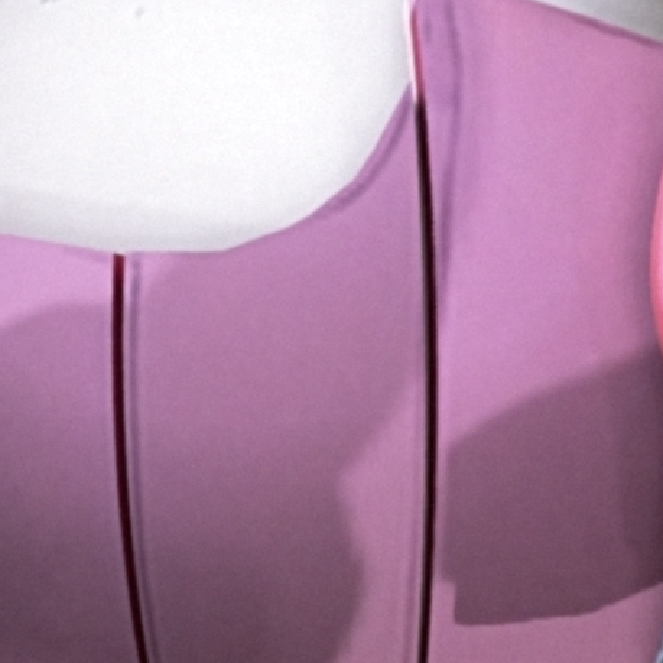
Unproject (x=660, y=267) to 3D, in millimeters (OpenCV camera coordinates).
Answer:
(68, -15, 91)

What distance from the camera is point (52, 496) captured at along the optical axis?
0.103 meters

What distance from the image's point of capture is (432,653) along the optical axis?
0.335 feet

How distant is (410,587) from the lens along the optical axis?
102 mm

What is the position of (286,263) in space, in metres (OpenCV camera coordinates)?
(-0.009, -0.013, 0.101)

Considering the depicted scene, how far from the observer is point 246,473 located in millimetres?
102

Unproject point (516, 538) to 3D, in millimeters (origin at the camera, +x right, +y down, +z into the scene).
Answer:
(41, 45, 101)

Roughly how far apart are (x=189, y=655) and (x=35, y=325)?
0.086 meters

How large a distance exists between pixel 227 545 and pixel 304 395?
0.038 meters

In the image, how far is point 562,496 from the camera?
101 mm

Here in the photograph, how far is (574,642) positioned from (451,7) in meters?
0.155

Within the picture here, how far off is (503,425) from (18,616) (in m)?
0.132

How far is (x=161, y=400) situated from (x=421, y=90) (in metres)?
0.087

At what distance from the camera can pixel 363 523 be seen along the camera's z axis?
0.334ft

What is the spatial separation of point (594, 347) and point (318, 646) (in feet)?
0.302

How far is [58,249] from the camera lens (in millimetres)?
102

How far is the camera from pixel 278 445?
102 mm

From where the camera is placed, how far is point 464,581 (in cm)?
10.2
